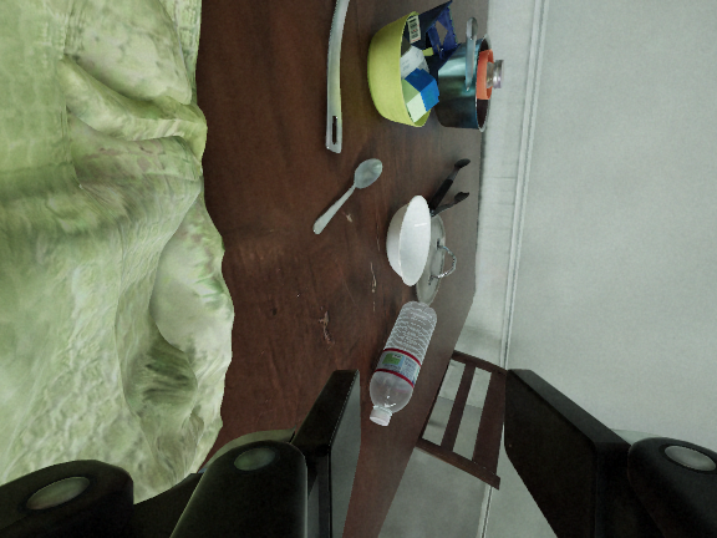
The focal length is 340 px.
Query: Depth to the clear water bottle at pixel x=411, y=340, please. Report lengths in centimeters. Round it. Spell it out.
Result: fifty-one centimetres
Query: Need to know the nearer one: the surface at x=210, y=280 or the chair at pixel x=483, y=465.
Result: the surface at x=210, y=280
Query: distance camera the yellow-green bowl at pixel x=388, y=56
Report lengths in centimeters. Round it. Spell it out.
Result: thirty-six centimetres
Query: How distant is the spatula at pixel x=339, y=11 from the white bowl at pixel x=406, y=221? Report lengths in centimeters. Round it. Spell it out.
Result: twenty-nine centimetres
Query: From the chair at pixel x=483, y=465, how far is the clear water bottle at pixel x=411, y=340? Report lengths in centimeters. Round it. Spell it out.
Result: sixty-nine centimetres
